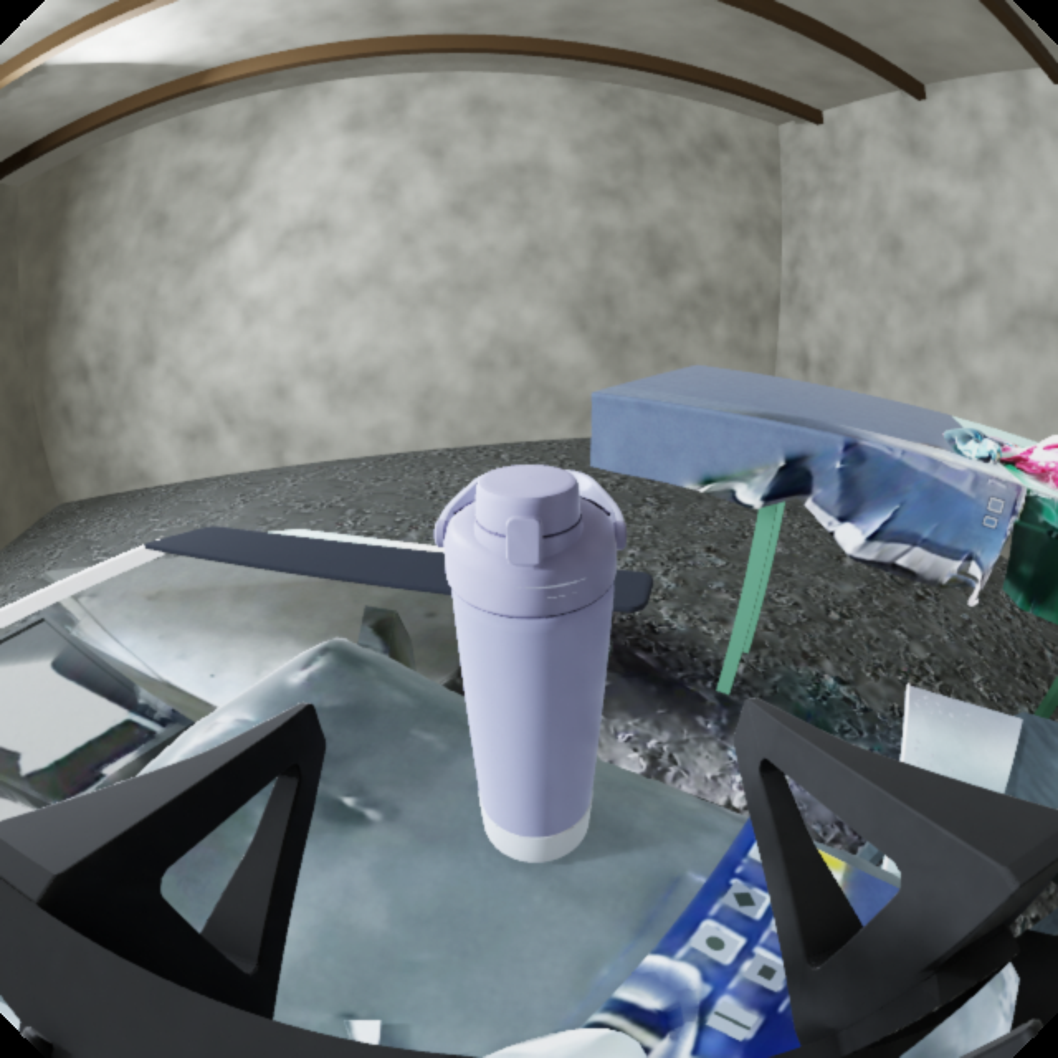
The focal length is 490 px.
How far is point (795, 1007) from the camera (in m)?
0.05
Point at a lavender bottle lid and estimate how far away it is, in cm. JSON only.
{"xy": [536, 519], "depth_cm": 16.0}
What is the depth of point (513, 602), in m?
0.17
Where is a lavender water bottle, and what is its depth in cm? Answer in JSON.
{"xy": [511, 680], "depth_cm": 18.6}
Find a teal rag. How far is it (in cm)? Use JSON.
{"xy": [972, 442], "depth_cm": 47.0}
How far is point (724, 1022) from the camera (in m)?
0.15
